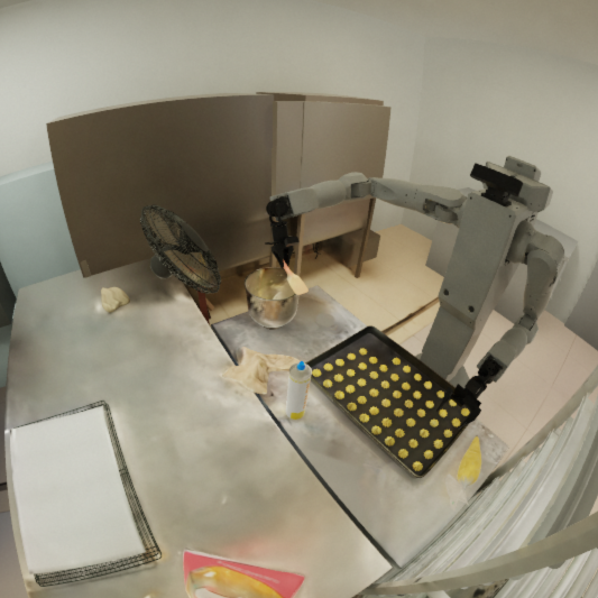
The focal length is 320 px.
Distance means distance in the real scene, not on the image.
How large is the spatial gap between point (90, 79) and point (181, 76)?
667 mm

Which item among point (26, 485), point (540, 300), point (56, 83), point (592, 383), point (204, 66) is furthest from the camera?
point (204, 66)

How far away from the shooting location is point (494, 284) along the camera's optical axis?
991 millimetres

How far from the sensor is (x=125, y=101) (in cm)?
167.9

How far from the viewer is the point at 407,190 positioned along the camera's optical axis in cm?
118.3

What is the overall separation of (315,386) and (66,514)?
95.2 centimetres

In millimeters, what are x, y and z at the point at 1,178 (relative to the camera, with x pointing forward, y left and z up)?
(1329, 1918, 735)

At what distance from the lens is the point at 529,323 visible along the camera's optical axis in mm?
1110

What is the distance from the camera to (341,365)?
1.22 meters

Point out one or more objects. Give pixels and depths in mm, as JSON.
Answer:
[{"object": "white paper sheet", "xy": [88, 487], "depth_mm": 708}, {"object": "piping bag", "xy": [472, 465], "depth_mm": 821}, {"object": "steel mixing bowl", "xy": [261, 294], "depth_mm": 1436}, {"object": "metal tray rack", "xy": [498, 533], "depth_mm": 410}, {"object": "full black baking tray", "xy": [373, 347], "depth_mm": 1320}]

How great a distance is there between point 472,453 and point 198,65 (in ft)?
8.92

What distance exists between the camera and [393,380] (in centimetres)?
118.0

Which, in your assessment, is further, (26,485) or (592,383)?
(26,485)

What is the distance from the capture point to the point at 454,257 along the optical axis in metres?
1.05

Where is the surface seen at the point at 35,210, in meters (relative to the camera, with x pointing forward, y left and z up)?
(1.444, 1.613, 0.511)

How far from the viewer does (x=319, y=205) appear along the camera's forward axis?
1188mm

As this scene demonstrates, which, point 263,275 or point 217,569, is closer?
point 217,569

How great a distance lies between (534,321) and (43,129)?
9.788 ft
